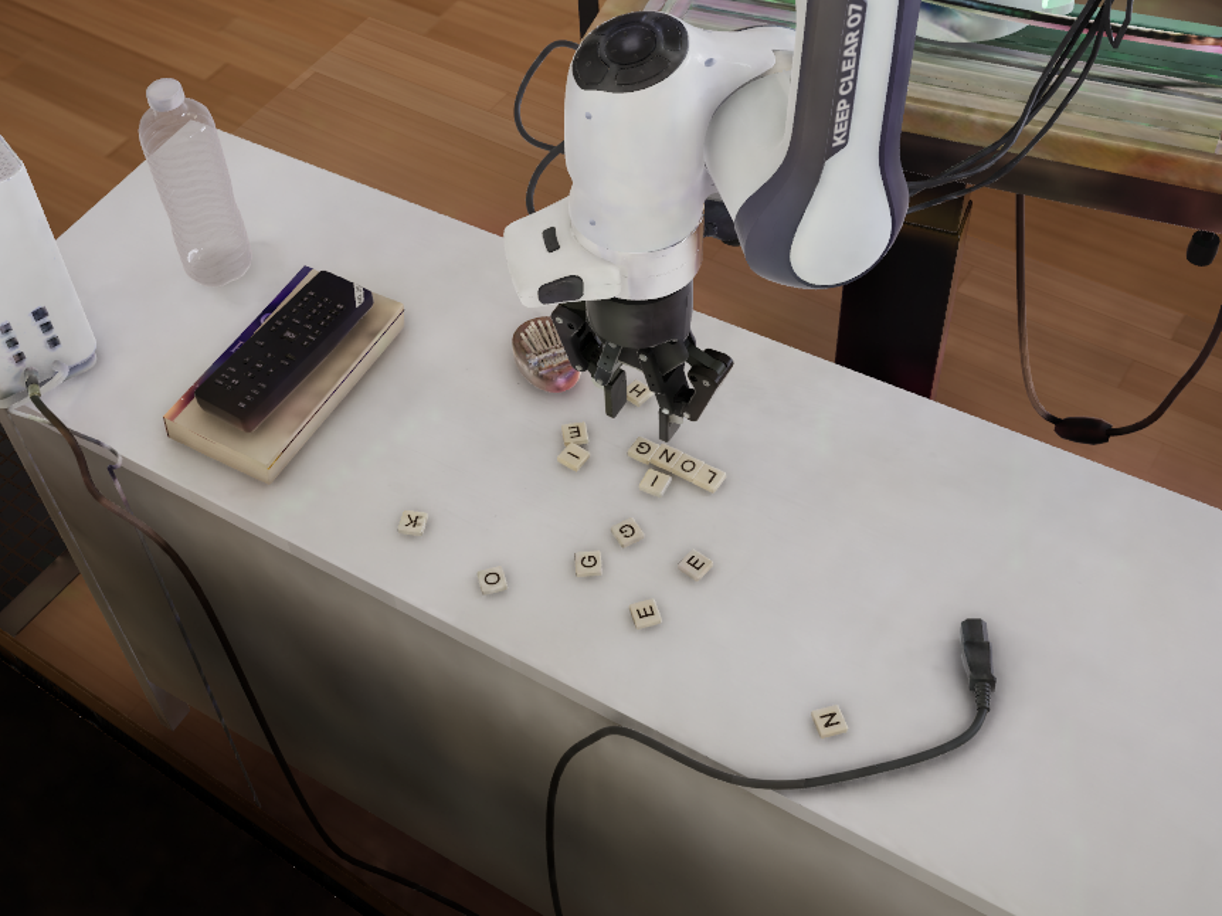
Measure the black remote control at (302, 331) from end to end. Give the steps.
Actual size ≈ 16.3 cm
Edge pixels: (216, 417), (352, 282)
Size in the image = sqrt((352 - 216)^2 + (417 - 282)^2) = 192 px
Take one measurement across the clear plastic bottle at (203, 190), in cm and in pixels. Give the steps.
Actual size ≈ 5.9 cm
Edge pixels: (163, 203), (230, 183)
Size in the image = sqrt((230 - 163)^2 + (203 - 183)^2) = 70 px
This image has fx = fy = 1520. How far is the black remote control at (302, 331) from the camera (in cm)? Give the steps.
Distance = focal length * actual size / size in the image = 1520 * 16.3 / 192 = 129.0 cm
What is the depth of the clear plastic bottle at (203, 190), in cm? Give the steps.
Distance = focal length * actual size / size in the image = 1520 * 5.9 / 70 = 128.1 cm
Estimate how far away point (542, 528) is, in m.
1.142
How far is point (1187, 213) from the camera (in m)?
1.233
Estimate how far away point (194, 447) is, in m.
1.221
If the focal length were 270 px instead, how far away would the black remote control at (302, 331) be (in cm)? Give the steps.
Distance = focal length * actual size / size in the image = 270 * 16.3 / 192 = 22.9 cm
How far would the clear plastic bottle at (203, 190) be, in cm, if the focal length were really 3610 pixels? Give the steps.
Distance = focal length * actual size / size in the image = 3610 * 5.9 / 70 = 304.3 cm
